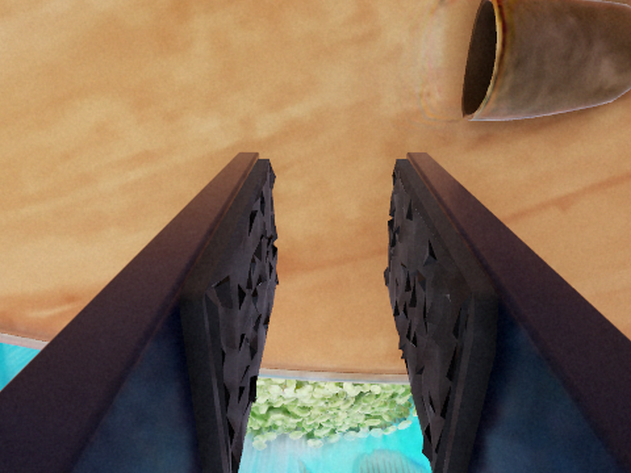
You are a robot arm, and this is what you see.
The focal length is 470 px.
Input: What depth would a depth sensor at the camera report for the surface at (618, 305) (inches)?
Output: 5
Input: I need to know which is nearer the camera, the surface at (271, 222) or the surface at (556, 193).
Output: surface at (271, 222)
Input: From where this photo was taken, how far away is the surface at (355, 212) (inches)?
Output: 5
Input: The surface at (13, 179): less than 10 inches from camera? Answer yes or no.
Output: yes
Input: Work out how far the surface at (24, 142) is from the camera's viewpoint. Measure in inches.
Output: 5
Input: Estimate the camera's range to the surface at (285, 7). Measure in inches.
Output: 4
